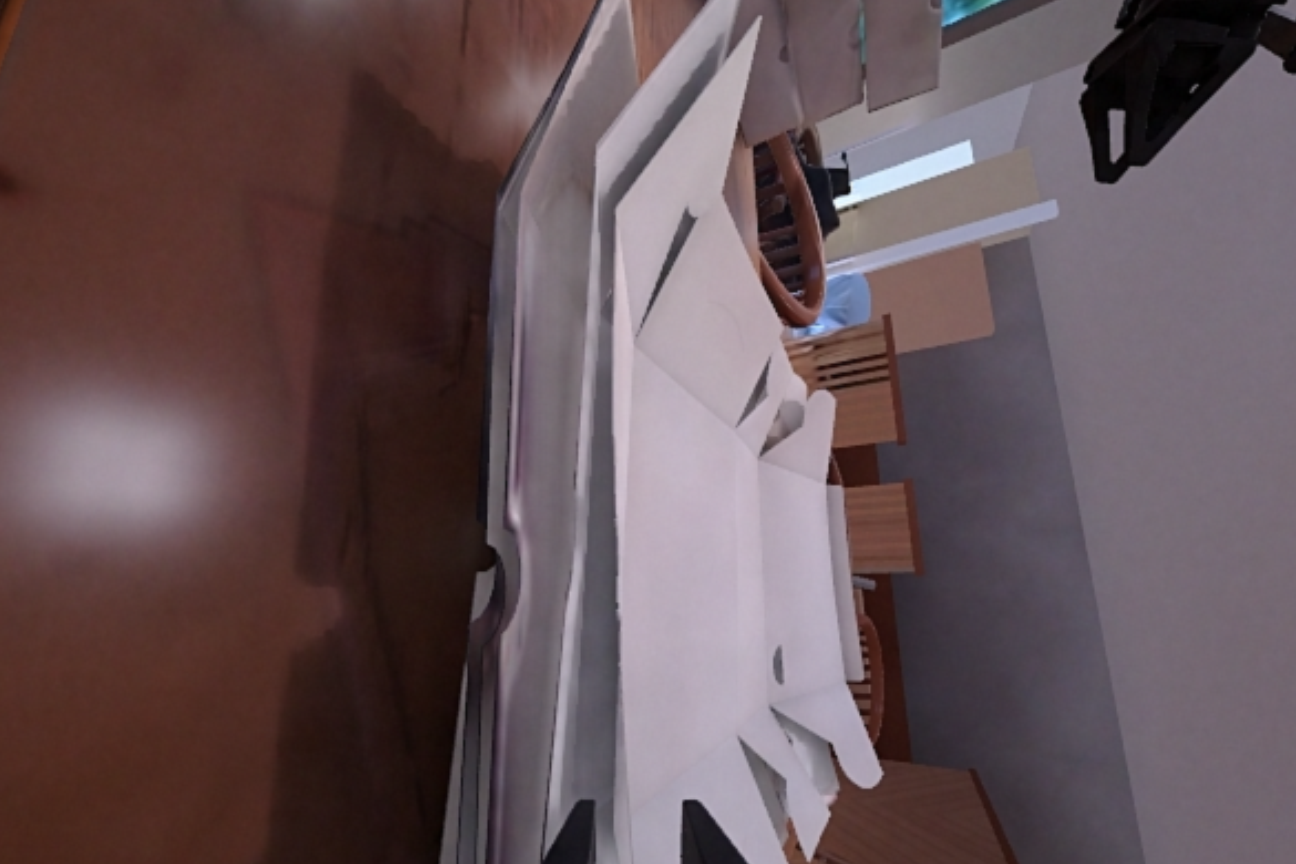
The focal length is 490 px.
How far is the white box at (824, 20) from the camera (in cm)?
48.4
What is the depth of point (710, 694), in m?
0.22
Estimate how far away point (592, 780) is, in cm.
15.4
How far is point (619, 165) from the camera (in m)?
0.11
